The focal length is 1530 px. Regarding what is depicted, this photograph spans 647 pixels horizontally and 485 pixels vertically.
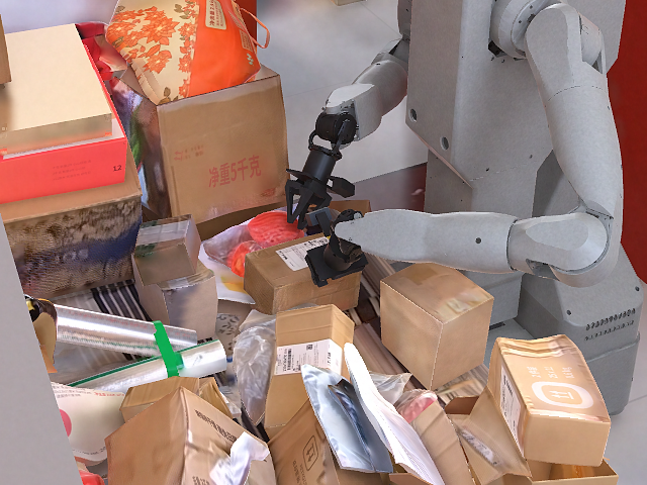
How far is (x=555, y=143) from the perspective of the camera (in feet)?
8.722

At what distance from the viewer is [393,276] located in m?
2.894

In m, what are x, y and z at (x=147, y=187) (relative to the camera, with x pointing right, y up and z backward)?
(-0.369, 0.115, -3.200)

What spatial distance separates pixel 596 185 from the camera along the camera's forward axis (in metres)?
2.579

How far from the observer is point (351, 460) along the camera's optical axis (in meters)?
2.393

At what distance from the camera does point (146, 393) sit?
8.800 feet

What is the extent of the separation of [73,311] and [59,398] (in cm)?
16.8

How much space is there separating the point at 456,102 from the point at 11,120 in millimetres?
839

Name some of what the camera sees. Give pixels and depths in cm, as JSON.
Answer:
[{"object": "white mailer bag", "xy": [409, 446], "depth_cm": 244.0}, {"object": "plain taped brown box", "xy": [418, 326], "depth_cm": 285.2}, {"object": "taped parcel", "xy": [552, 426], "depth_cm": 227.1}]

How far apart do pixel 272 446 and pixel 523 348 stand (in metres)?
0.441

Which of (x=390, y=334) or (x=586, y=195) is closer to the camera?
(x=586, y=195)

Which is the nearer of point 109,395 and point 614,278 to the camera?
point 109,395

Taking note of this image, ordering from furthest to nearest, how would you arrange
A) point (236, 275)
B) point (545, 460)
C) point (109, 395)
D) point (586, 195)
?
point (236, 275) > point (109, 395) > point (586, 195) > point (545, 460)

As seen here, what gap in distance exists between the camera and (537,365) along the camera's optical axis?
2.401 metres

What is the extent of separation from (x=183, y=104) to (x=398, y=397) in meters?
0.736

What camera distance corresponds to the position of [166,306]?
9.658 ft

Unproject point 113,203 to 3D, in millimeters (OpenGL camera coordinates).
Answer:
(-410, 76, -2990)

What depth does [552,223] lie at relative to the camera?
256.4 centimetres
